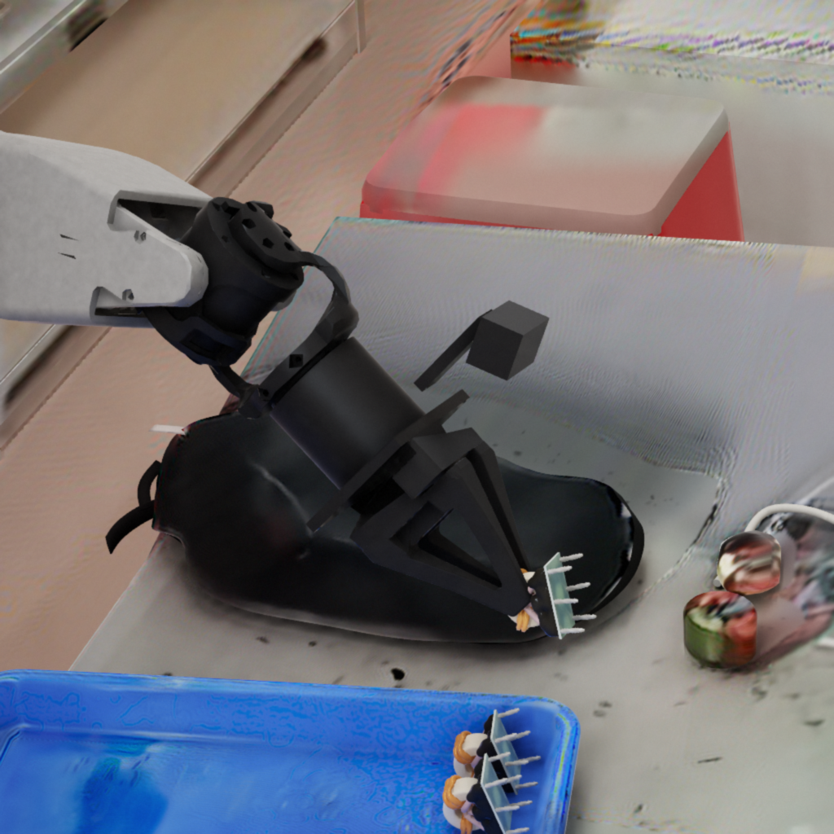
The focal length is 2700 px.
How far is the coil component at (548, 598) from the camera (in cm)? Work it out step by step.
True size ~ 3.5 cm
Edges: (541, 568), (559, 637)
Apparent size = sqrt((559 - 541)**2 + (637 - 568)**2) = 71 px
Depth = focal length * true size / apparent size = 2700 * 3.5 / 71 = 133.1 cm
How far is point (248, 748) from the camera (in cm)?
142.2
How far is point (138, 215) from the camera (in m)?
1.375
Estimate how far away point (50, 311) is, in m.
1.337
